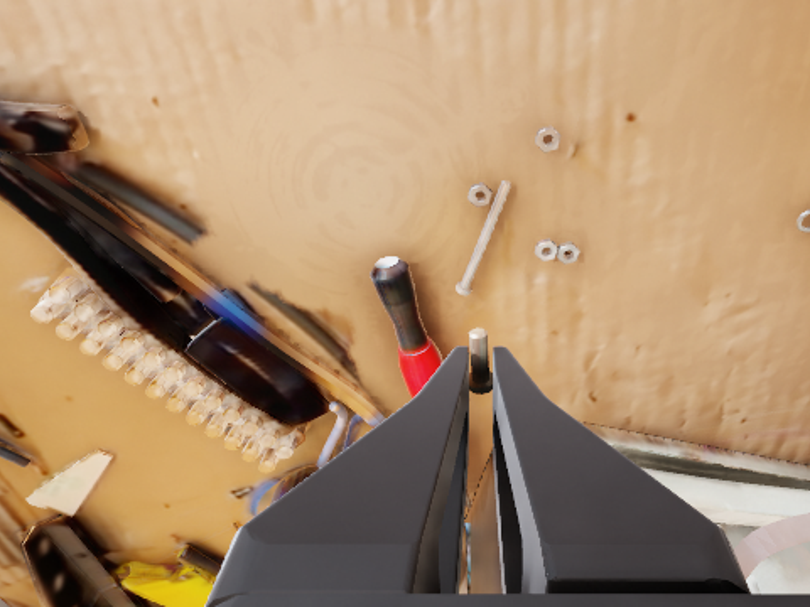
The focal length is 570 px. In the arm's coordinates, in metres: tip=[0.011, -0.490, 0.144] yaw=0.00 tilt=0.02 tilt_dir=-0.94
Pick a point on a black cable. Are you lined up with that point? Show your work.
Black cable: at (16, 161)
Spot straight below the gripper: (478, 232)
Offset right in the picture ≈ -0.137 m
Offset up in the picture ≈ 0.028 m
Picture right, in the arm's axes = (cos(yaw), sin(yaw)) = (cos(0.00), sin(0.00)) = (1.000, 0.000)
Picture up, in the arm's axes = (-sin(yaw), cos(yaw)) = (0.000, 1.000)
Move = offset right × picture right + offset up × picture up = -0.137 × (1.000, 0.000) + 0.028 × (0.000, 1.000) = (-0.137, 0.028) m
Target = tip + move = (0.011, -0.490) + (-0.137, 0.028) = (-0.126, -0.462) m
Length of the move = √((-0.137)² + 0.028²) = 0.140 m
Lined up (within 0.02 m)? 0.140 ≥ 0.02, so no
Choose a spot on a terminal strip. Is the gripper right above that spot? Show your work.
Terminal strip: at (118, 339)
Spot straight below the gripper: (478, 232)
Offset right in the picture ≈ -0.129 m
Offset up in the picture ≈ -0.037 m
Picture right, in the arm's axes = (cos(yaw), sin(yaw)) = (cos(0.00), sin(0.00)) = (1.000, 0.000)
Picture up, in the arm's axes = (-sin(yaw), cos(yaw)) = (0.000, 1.000)
Move = offset right × picture right + offset up × picture up = -0.129 × (1.000, 0.000) + (-0.037) × (0.000, 1.000) = (-0.129, -0.037) m
Target = tip + move = (0.011, -0.490) + (-0.129, -0.037) = (-0.118, -0.527) m
Length of the move = √((-0.129)² + (-0.037)²) = 0.134 m
Lined up (within 0.02 m)? 0.134 ≥ 0.02, so no
